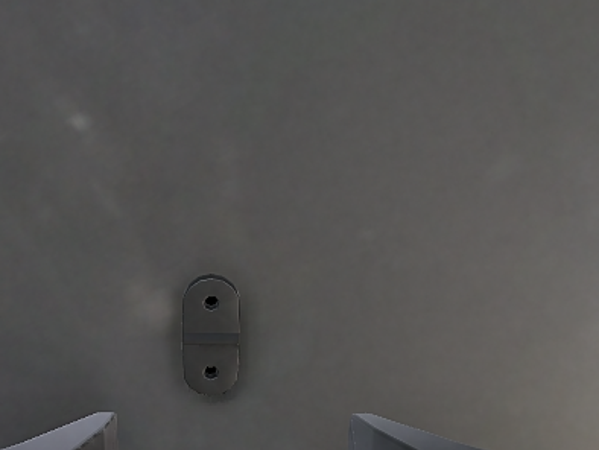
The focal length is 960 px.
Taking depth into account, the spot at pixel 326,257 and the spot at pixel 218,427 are 3.8 cm apart.
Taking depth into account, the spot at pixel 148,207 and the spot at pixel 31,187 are 2.0 cm apart.
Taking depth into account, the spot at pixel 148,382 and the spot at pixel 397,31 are 7.4 cm apart.
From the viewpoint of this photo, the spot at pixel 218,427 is 17.5 cm away.
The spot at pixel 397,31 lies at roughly 15.9 cm from the camera.
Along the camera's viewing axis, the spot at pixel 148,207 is 16.2 cm out.
